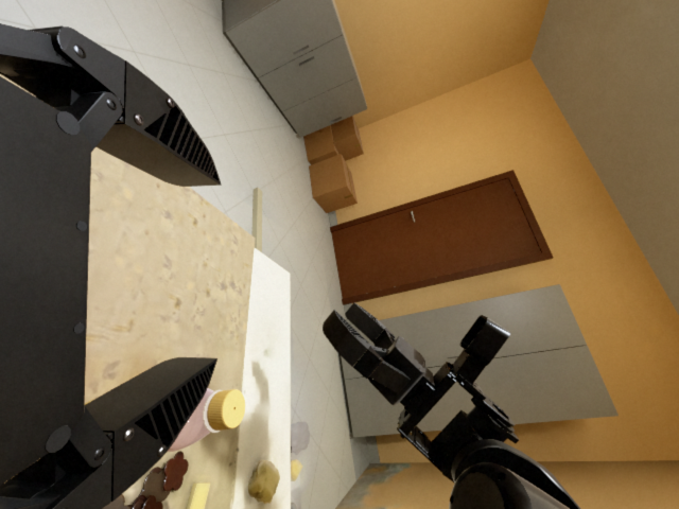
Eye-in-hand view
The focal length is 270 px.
Tell me the distance from the viewpoint to the reddish-brown flower-shaped disc at x=173, y=480.
a) 0.207 m b) 0.339 m c) 0.555 m
Answer: b
What distance separates the long yellow block at x=199, y=489 from the camera?
a) 0.223 m b) 0.365 m
Answer: b
Tell me which of point x=285, y=490 and point x=35, y=84 is more distant from the lens.
a) point x=285, y=490 b) point x=35, y=84
Answer: a
How far into the scene is point x=91, y=361, counting from the camera?
a) 0.548 m b) 0.163 m c) 0.299 m d) 1.006 m
Answer: c
